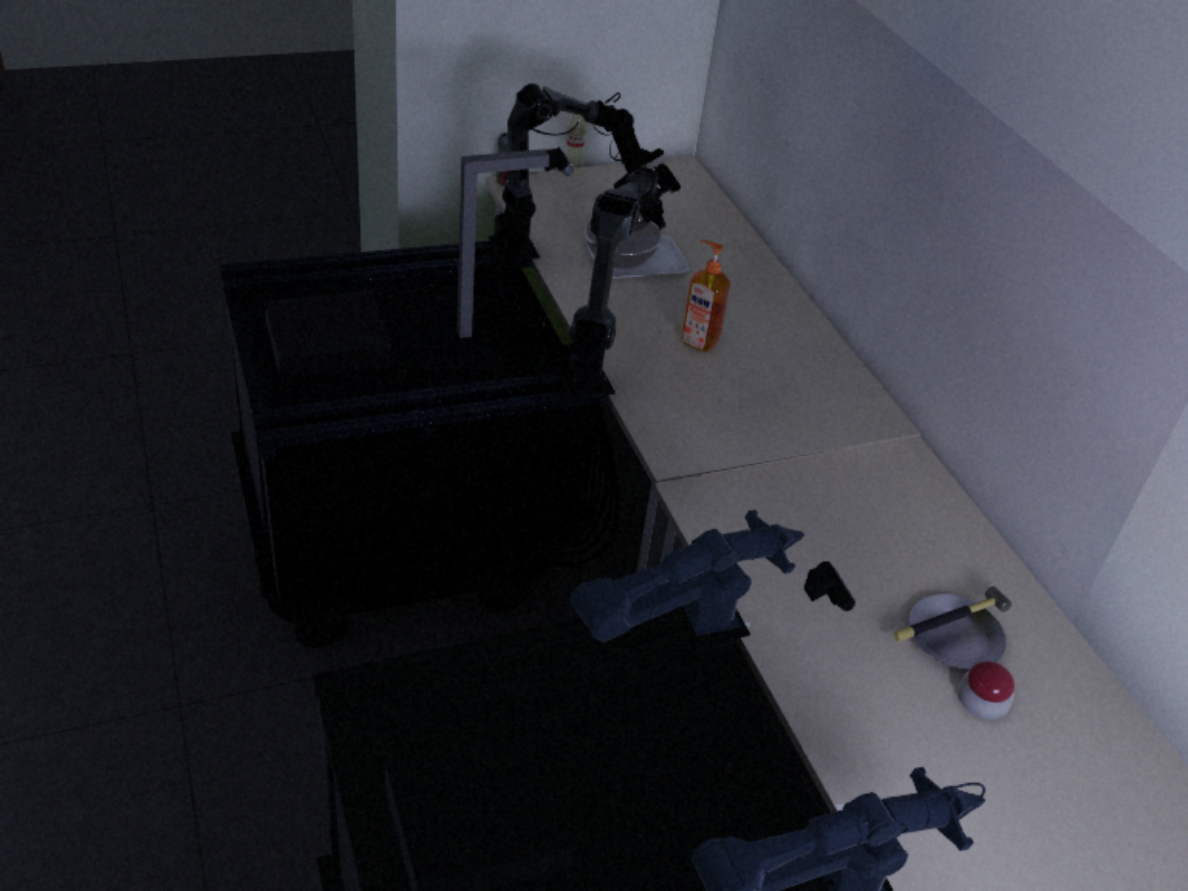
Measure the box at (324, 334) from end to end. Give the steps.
True size ~ 26.9 cm
Opposite edges: (271, 341), (385, 328)
Size in the image = sqrt((385 - 271)**2 + (341 - 328)**2) = 115 px
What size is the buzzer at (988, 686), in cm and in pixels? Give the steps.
True size ~ 10.8 cm
Opposite edges: (975, 714), (1000, 663)
Size in the image = sqrt((1000 - 975)**2 + (714 - 663)**2) = 57 px
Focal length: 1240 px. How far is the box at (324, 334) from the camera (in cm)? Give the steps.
Distance = focal length * true size / size in the image = 1240 * 26.9 / 115 = 290.1 cm
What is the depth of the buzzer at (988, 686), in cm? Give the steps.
Distance = focal length * true size / size in the image = 1240 * 10.8 / 57 = 234.9 cm
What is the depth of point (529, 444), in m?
3.001
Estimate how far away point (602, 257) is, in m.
2.795
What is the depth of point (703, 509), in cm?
274.4
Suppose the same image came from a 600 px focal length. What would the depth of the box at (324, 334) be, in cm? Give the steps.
Distance = focal length * true size / size in the image = 600 * 26.9 / 115 = 140.3 cm
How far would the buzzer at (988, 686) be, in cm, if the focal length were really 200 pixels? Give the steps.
Distance = focal length * true size / size in the image = 200 * 10.8 / 57 = 37.9 cm
